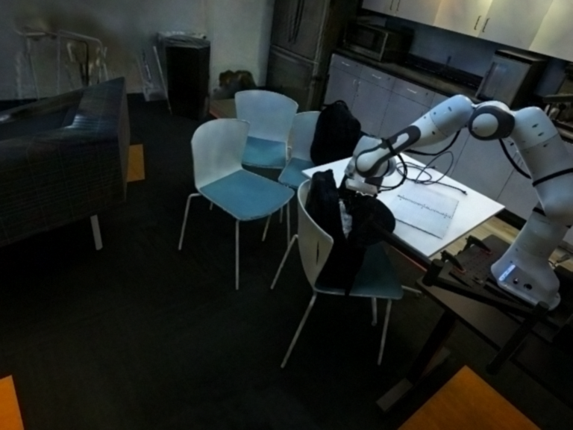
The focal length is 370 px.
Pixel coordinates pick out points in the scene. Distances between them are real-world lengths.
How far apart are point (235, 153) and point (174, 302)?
94.7cm

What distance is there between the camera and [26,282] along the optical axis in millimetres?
1955

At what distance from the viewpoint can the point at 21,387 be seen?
1.525 meters

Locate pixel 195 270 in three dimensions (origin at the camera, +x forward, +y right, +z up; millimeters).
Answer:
(2209, -545, -331)

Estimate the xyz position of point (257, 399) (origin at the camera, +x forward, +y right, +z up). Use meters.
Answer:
(1.630, -0.126, -0.812)

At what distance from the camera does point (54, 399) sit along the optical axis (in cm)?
150.4

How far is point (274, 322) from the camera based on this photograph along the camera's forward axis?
1.983 m

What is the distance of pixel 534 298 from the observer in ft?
3.998

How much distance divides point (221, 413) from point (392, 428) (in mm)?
747

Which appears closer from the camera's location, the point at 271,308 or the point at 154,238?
the point at 271,308

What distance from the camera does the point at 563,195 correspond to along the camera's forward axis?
103.6cm

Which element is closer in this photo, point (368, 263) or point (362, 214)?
point (362, 214)

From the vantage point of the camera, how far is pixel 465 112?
1.163 meters

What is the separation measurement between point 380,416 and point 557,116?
1556 millimetres

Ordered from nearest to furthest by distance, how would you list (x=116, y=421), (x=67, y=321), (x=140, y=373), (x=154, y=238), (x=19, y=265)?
1. (x=116, y=421)
2. (x=140, y=373)
3. (x=67, y=321)
4. (x=19, y=265)
5. (x=154, y=238)

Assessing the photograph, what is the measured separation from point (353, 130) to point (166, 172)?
5.245 ft

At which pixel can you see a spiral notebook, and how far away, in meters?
(441, 207), 1.801 meters

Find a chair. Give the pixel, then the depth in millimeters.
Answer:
(219,175), 2254 millimeters

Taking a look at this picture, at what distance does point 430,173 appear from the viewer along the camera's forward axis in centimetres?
211.5
